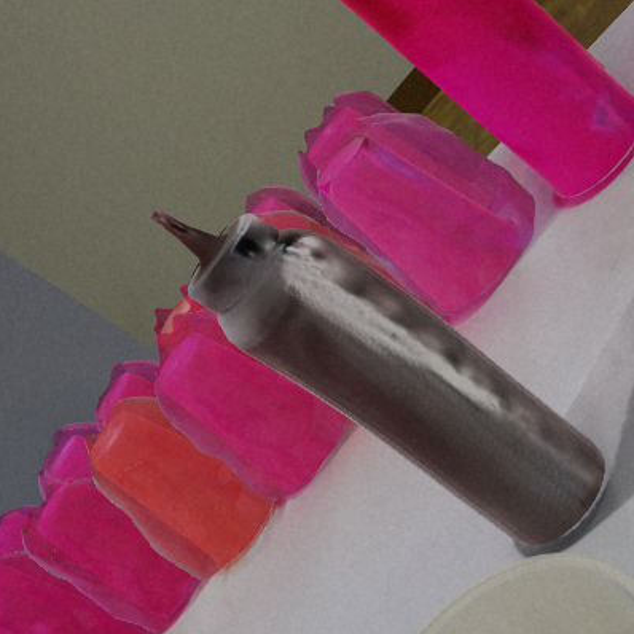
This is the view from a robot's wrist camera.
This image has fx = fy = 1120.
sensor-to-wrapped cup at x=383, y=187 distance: 0.66 m
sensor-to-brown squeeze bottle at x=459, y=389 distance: 0.46 m
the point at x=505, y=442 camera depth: 0.47 m
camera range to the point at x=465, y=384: 0.46 m
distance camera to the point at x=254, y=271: 0.43 m
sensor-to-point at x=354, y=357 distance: 0.44 m
